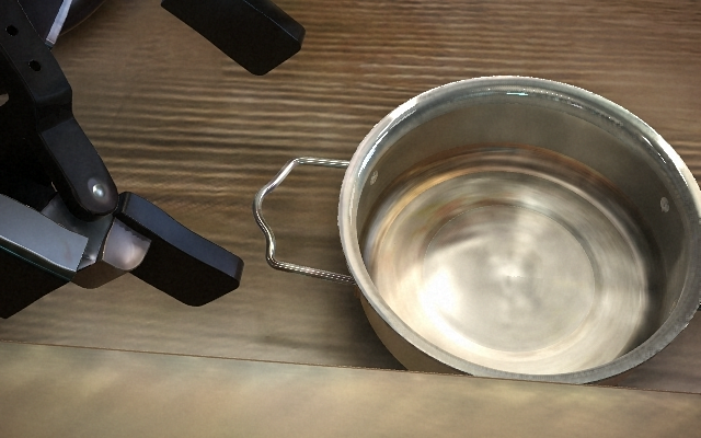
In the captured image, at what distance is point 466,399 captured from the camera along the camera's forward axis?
0.158m

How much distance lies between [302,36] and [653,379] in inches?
5.36

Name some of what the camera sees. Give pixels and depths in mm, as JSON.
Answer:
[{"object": "silver pot", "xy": [529, 232], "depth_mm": 327}]

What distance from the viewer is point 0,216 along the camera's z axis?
224mm

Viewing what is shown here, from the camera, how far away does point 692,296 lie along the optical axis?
28.3 centimetres

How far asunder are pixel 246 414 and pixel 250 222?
17.5cm

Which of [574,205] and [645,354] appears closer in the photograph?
[645,354]

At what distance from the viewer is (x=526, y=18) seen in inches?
14.90

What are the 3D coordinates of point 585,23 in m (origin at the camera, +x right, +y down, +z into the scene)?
(0.080, -0.066, 0.378)

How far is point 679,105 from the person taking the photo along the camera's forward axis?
0.358 meters

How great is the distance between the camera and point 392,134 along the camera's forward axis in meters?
0.312

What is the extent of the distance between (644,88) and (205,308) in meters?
0.160

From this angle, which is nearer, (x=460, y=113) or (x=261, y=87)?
(x=460, y=113)

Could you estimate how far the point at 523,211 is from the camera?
33.1 cm

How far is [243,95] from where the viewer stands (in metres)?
0.356

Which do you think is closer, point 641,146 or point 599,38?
point 641,146

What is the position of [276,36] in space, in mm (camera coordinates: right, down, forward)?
(-21, -51, 315)
